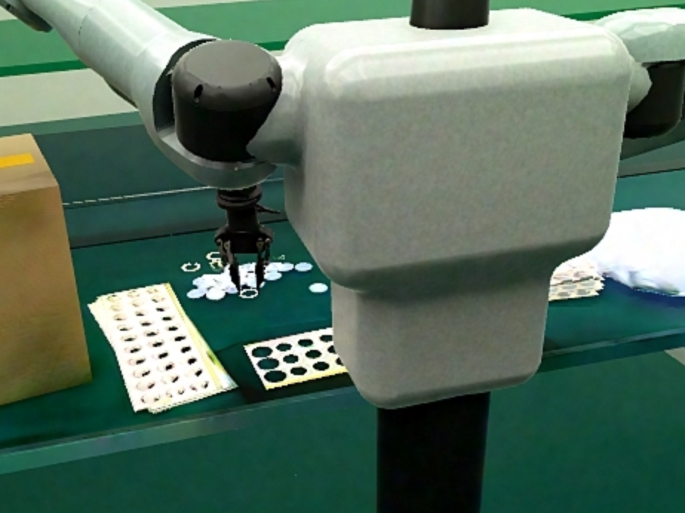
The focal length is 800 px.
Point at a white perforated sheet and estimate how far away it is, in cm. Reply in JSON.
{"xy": [206, 377], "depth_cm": 114.6}
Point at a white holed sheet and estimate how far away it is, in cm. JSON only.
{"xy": [300, 362], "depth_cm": 118.2}
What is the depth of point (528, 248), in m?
0.761
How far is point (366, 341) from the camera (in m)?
0.809
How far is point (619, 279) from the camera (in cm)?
135.7
